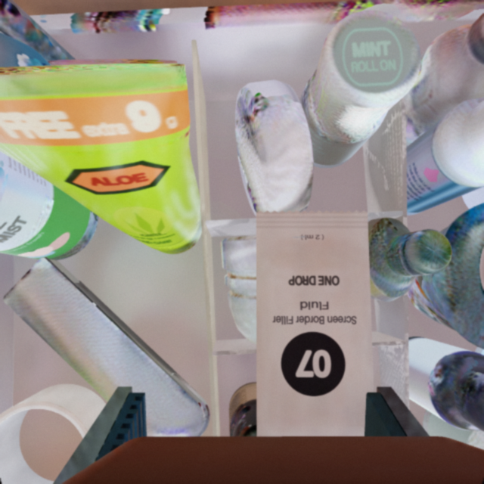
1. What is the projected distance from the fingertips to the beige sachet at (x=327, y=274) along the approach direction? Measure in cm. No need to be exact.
~5 cm
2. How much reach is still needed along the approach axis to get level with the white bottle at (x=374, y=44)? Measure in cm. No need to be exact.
~5 cm
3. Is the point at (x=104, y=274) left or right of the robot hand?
left
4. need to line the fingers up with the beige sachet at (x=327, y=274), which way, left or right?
right
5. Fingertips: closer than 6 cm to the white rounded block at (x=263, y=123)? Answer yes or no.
no
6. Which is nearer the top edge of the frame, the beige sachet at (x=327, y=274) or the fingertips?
the beige sachet at (x=327, y=274)
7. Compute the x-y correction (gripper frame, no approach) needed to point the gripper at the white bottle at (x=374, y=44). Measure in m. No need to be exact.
0.04 m right / 0.10 m up
